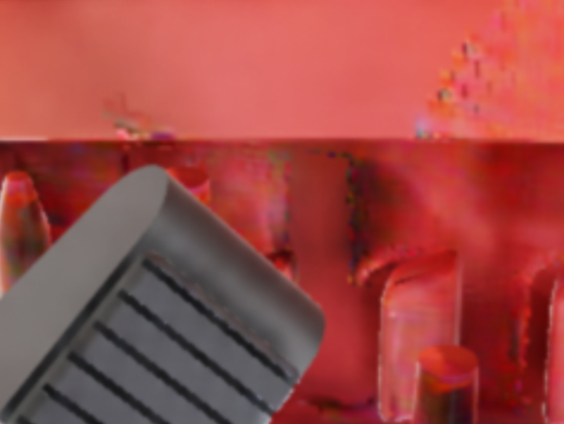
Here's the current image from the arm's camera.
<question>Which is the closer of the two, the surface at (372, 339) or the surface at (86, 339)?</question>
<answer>surface at (86, 339)</answer>
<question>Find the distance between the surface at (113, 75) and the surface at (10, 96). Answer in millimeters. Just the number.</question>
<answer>14</answer>
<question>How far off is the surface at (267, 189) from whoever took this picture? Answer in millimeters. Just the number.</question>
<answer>193</answer>
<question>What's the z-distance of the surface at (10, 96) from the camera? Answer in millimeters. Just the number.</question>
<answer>188</answer>
